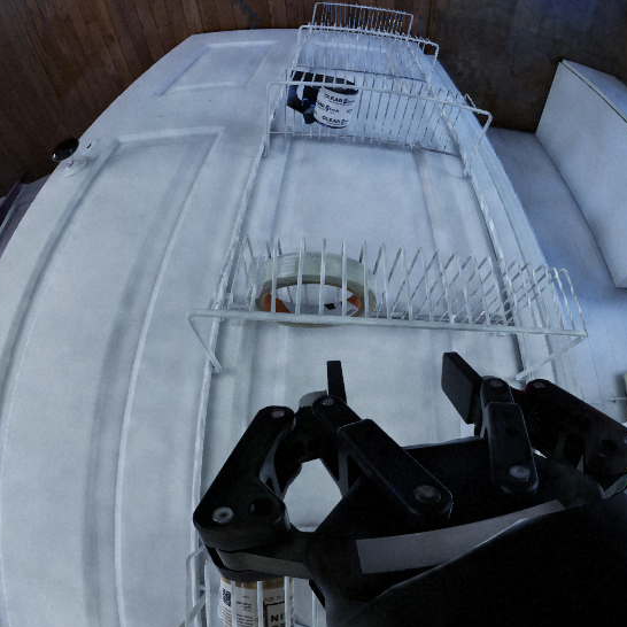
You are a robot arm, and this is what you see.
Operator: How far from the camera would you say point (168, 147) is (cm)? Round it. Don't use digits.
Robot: Forty-five centimetres
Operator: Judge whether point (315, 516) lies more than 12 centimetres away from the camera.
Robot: Yes
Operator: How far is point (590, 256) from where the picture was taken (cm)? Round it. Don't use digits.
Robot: Seventy-three centimetres
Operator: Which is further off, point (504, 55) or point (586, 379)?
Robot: Point (504, 55)
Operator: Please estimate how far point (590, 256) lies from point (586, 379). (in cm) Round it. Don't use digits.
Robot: Forty-one centimetres
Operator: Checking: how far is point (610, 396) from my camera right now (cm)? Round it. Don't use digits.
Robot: Fifty-five centimetres
